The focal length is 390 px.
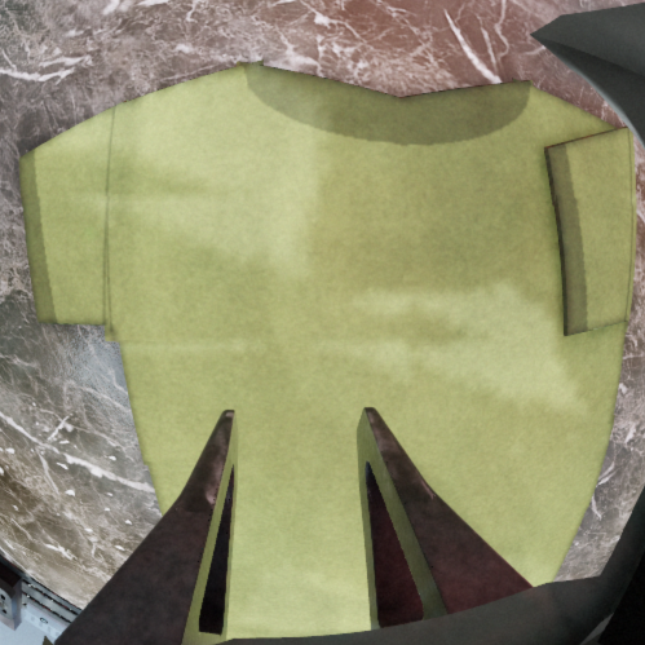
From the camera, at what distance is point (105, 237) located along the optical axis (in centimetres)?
17.4

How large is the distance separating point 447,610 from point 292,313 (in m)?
0.149

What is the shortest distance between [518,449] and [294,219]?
184 millimetres

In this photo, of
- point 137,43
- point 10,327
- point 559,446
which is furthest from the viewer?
point 559,446

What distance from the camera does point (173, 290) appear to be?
181 mm

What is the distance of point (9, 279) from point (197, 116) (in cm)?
15.2

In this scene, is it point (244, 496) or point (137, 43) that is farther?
point (244, 496)

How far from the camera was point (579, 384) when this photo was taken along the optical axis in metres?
0.200

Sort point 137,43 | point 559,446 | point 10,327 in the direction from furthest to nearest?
point 559,446 > point 10,327 > point 137,43

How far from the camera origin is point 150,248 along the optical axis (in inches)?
6.93

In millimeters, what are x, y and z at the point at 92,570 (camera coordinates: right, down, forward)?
(-175, 211, 237)

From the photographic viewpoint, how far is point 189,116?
0.531ft

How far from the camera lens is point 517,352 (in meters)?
0.194

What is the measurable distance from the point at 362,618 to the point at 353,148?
1.034 feet

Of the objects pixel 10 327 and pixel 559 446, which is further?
pixel 559 446

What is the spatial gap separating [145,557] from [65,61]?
24.4cm

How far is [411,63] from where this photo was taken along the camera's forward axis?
0.163 meters

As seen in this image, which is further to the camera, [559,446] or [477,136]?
[559,446]

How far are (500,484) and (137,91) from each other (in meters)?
0.306

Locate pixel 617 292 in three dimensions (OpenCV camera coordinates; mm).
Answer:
(173, -10, 185)

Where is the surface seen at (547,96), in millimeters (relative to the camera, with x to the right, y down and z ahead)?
(126, -115, 163)

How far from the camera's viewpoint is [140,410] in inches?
7.72

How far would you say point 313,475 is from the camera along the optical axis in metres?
0.206
